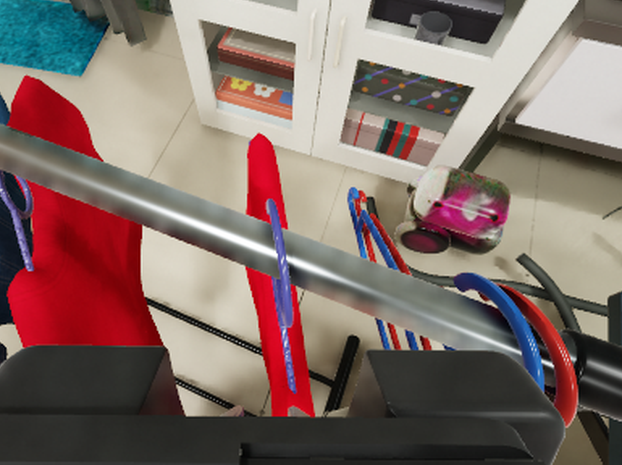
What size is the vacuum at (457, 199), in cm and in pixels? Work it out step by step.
Actual size ≈ 22.9 cm
Edge pixels: (444, 251), (465, 171)
Apparent size = √((465 - 444)² + (251 - 171)²) = 83 px
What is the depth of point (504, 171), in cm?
132.6
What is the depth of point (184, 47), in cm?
109.2
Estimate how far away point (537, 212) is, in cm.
126.2
